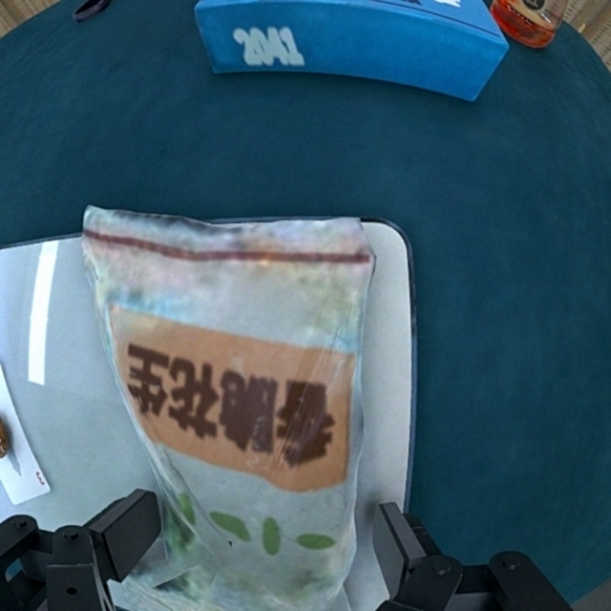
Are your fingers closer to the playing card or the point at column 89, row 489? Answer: The nearer one: the point at column 89, row 489.
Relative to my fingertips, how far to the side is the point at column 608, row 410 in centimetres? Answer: Something like 21.1 cm right.
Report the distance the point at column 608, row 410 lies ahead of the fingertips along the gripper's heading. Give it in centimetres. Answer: Roughly 1.6 cm ahead of the tips.
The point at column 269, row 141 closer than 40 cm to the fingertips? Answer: yes
